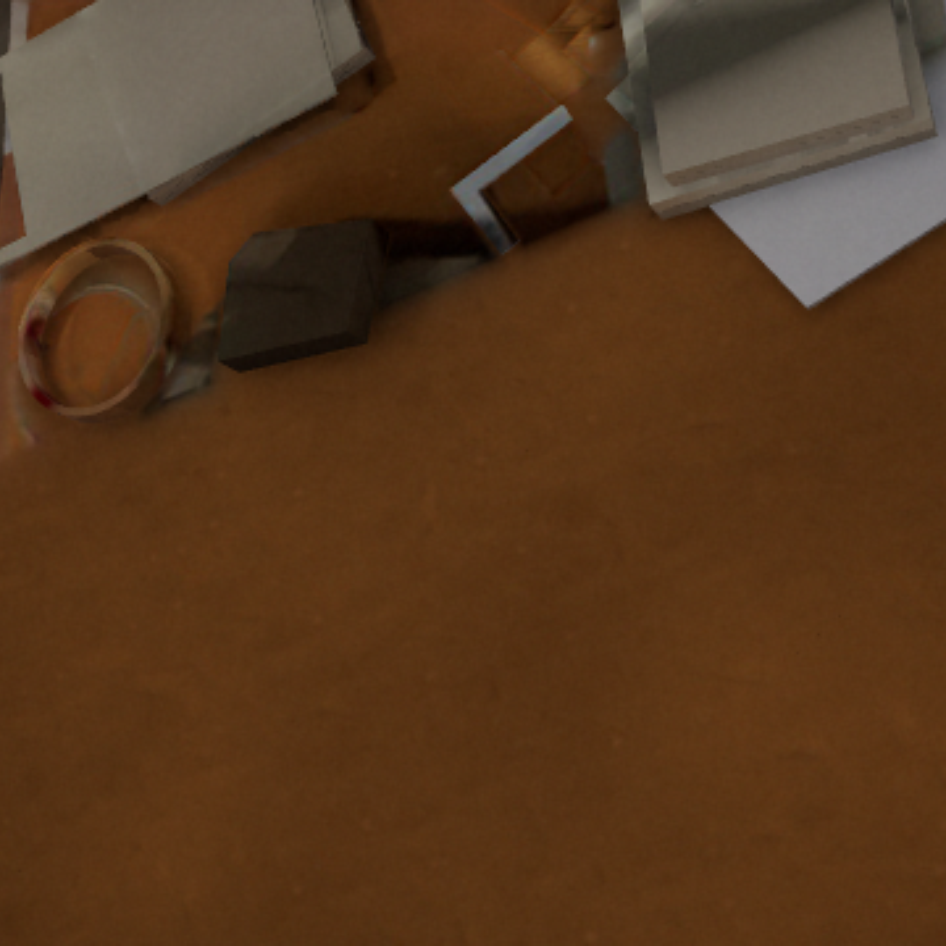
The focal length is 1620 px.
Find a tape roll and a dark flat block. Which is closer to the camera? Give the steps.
Tape roll: pixel (48, 290), depth ≈ 79.5 cm
Dark flat block: pixel (287, 311), depth ≈ 71.5 cm
Depths: 71.5 < 79.5
Answer: dark flat block
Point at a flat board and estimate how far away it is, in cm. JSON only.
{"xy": [119, 93], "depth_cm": 79.9}
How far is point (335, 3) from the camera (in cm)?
75.4
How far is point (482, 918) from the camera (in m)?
0.629
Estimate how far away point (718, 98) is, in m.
0.630
